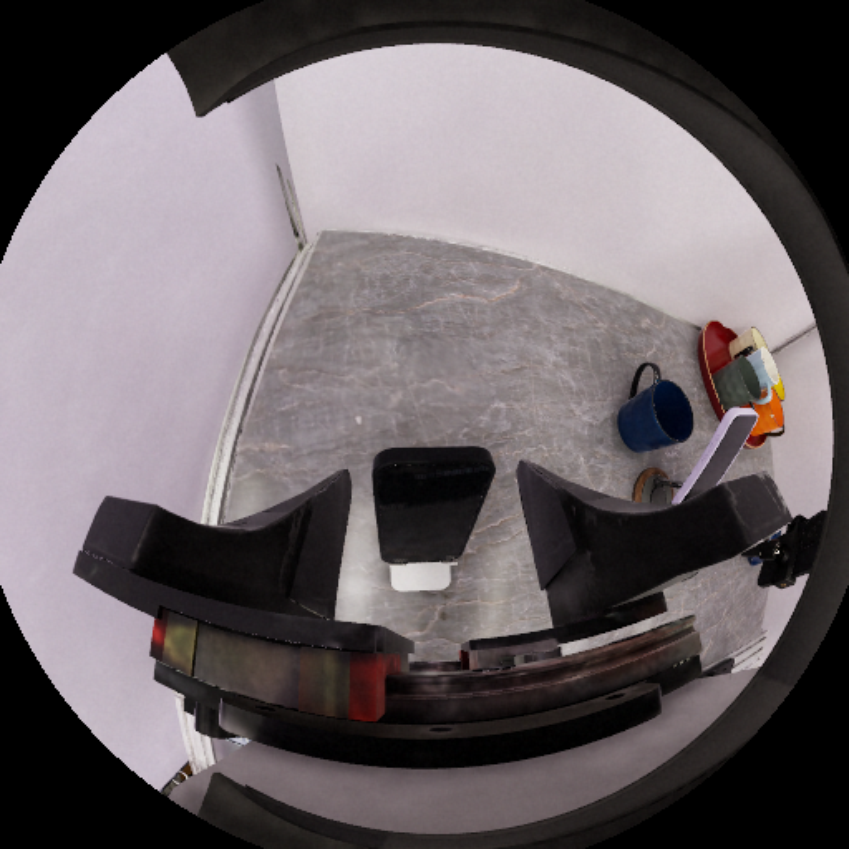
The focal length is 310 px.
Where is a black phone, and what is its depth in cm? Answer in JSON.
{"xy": [415, 494], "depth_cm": 19.7}
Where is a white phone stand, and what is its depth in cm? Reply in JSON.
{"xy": [433, 572], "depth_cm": 31.8}
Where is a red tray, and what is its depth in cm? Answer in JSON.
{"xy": [710, 354], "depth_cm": 46.0}
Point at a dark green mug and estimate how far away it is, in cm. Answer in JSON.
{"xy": [732, 387], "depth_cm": 37.6}
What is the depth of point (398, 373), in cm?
38.8
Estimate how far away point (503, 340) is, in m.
0.42
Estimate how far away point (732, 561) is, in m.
0.35
